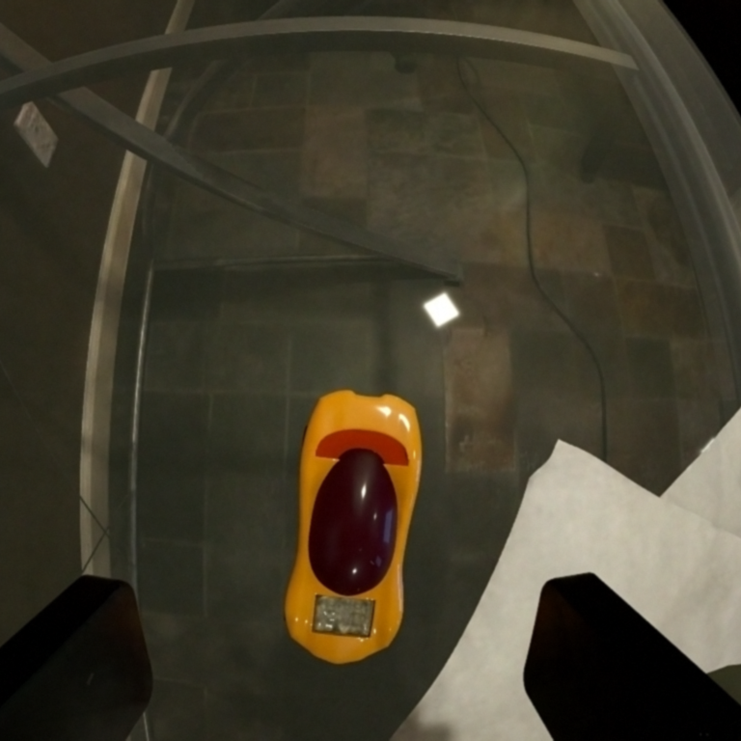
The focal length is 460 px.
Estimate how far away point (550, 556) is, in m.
0.116
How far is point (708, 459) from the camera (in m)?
0.126
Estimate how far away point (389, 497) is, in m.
0.109
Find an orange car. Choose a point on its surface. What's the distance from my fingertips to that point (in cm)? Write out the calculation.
Where the fingertips would meet: pixel (338, 638), depth: about 6.1 cm
Orange car: pixel (347, 562), depth: about 10.3 cm
Forward = object depth - fingertip depth = 10.3 - 6.1 = 4.2 cm
Right of the fingertips: about 0.2 cm
Down from the fingertips: about 0.6 cm
Total distance = sqrt(forward^2 + right^2 + down^2) = sqrt(4.2^2 + 0.2^2 + 0.6^2) = 4.2 cm
